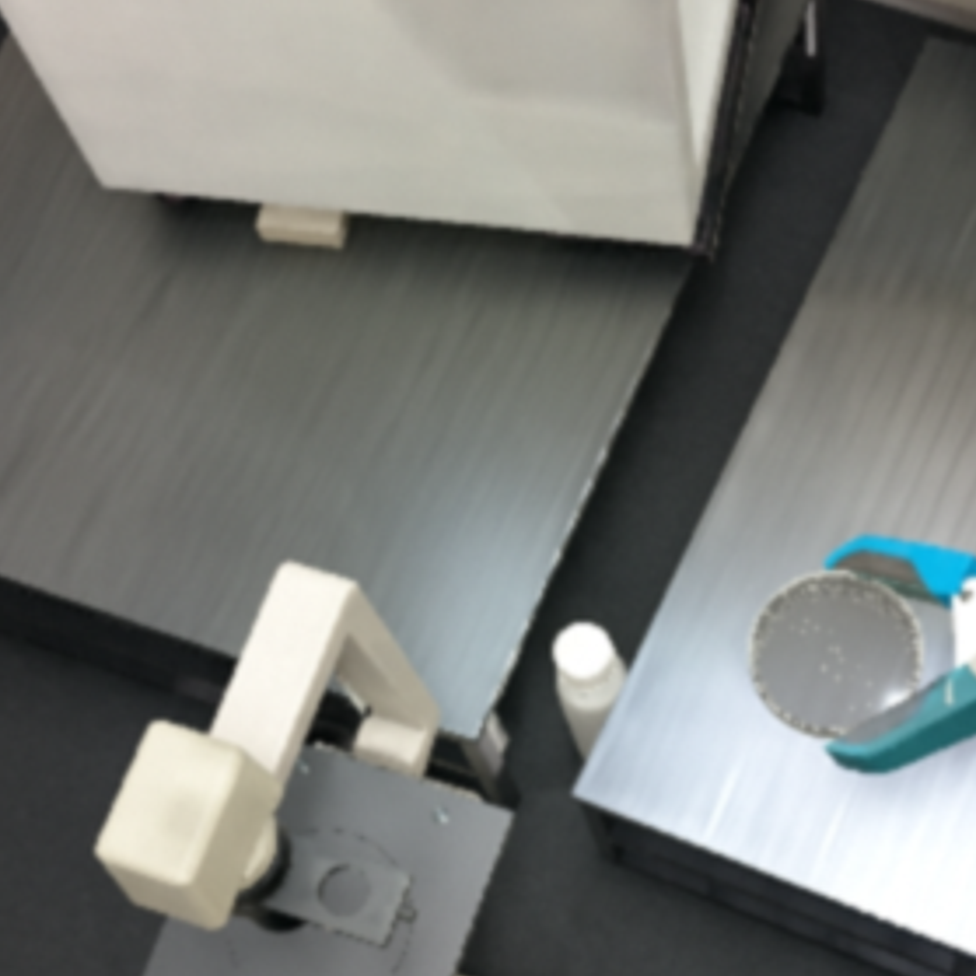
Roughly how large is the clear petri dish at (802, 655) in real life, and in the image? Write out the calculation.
Physical span ≈ 10.1 cm
Opposite edges: (759, 692), (908, 605)
Span in the image = √((908 − 759)² + (692 − 605)²) = 173 px
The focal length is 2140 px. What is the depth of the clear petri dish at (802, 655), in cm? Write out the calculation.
Distance = focal length × physical span / span in the image = 2140 × 10.1 / 173 = 124.9 cm
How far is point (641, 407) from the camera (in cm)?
154.4
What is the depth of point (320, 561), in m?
1.342
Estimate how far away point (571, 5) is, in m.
1.144
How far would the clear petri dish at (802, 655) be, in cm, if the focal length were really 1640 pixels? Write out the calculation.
Distance = focal length × physical span / span in the image = 1640 × 10.1 / 173 = 95.7 cm
